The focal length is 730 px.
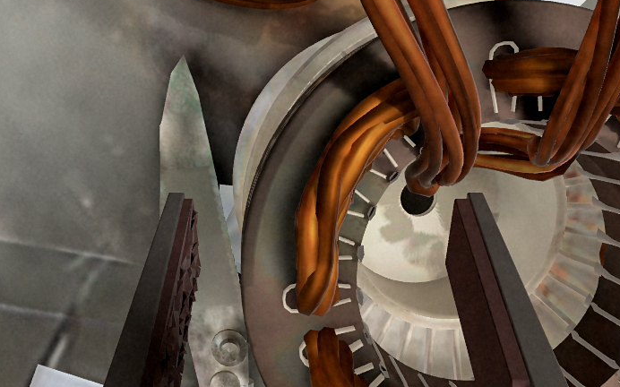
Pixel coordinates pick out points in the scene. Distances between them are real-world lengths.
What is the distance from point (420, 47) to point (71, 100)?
8.10 inches

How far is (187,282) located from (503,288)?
0.06 m

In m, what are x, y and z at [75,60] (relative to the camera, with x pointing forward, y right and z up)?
(0.299, -0.097, 0.055)

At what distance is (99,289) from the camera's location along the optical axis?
1.026 ft

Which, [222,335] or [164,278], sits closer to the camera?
[164,278]

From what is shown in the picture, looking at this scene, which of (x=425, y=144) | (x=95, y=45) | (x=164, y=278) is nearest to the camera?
(x=164, y=278)

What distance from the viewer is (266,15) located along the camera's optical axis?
307 mm

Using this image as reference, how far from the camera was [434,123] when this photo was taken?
15.3 centimetres

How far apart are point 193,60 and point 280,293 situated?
0.16 m

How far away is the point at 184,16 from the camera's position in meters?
0.30

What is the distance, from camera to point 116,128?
1.000ft

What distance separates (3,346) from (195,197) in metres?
0.11

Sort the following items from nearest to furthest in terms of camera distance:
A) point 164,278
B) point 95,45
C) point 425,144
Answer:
point 164,278
point 425,144
point 95,45

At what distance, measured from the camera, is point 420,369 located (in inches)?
9.38

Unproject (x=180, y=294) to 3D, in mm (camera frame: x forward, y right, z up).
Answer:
(141, -25, -20)

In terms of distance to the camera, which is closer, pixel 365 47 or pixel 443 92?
pixel 443 92

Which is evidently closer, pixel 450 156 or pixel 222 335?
pixel 450 156

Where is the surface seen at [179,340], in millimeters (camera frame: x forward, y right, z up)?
(142, -26, -29)

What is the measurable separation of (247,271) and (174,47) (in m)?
0.16

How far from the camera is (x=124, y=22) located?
0.30 meters

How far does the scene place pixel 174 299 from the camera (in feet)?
0.45

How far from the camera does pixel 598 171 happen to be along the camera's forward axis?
199 mm

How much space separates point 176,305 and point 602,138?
0.363 ft
